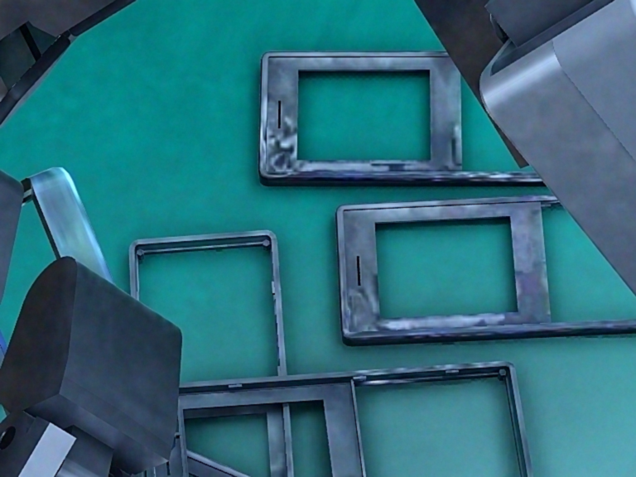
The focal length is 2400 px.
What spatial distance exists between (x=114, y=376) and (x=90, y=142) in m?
0.492

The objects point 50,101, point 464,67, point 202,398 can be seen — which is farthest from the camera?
point 50,101

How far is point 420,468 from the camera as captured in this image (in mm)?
805

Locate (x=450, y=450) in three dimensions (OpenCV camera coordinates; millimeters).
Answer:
(45, 71, 807)

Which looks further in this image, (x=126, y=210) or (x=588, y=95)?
(x=126, y=210)

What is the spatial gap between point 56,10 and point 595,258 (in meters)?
0.451

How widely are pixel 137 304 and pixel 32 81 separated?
6.4cm

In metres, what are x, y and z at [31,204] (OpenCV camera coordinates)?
(-0.101, -0.012, 0.849)

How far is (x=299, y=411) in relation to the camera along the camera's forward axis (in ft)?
2.671

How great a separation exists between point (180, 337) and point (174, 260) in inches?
17.70

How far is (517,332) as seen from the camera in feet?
2.681

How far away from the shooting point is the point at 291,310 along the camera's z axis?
83.0cm

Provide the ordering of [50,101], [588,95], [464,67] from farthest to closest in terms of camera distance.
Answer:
1. [50,101]
2. [464,67]
3. [588,95]

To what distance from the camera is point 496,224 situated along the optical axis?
0.842 metres

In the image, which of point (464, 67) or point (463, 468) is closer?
point (464, 67)

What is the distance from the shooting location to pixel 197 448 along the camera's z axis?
0.809m

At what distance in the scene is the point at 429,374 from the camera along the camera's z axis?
81.0 cm

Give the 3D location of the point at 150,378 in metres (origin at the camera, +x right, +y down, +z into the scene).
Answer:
(-0.026, 0.022, 0.379)

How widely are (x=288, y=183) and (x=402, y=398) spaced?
0.293 feet

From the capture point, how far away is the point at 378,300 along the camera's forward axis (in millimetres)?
824

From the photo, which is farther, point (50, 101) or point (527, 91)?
point (50, 101)

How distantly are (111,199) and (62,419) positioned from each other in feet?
1.587

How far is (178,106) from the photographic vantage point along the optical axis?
0.864m
